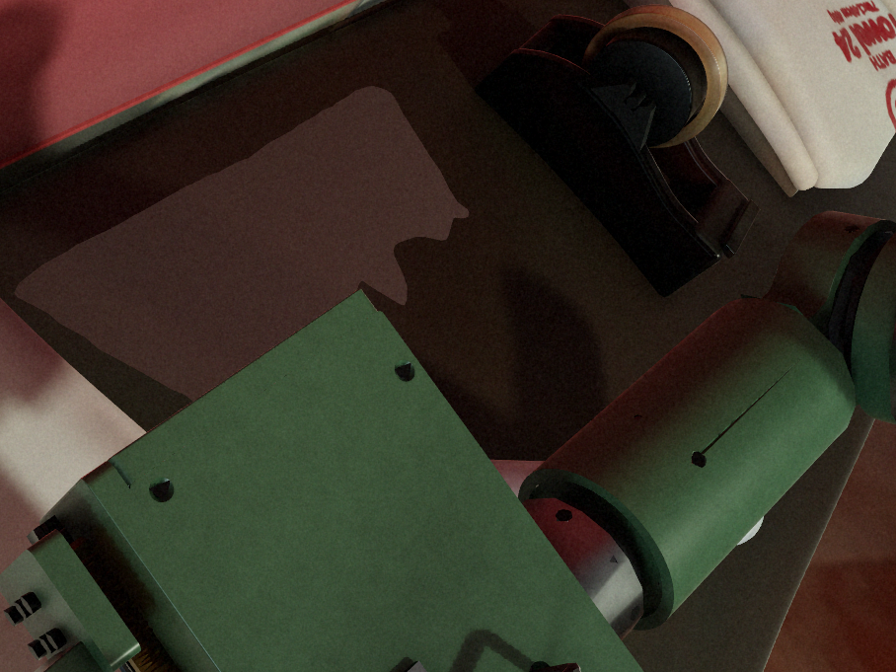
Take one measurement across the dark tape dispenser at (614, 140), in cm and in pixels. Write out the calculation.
Actual size ≈ 19.0 cm
Opposite edges: (525, 42), (721, 258)
Apparent size = sqrt((721 - 525)^2 + (258 - 42)^2) = 292 px
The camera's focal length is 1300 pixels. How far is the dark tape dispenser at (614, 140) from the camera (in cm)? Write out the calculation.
Depth = focal length * actual size / apparent size = 1300 * 19.0 / 292 = 84.6 cm
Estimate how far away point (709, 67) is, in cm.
82.4
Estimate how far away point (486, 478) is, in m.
0.262
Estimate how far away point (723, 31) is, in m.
1.051
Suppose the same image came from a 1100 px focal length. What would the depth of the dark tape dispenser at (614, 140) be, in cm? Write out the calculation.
Depth = focal length * actual size / apparent size = 1100 * 19.0 / 292 = 71.6 cm
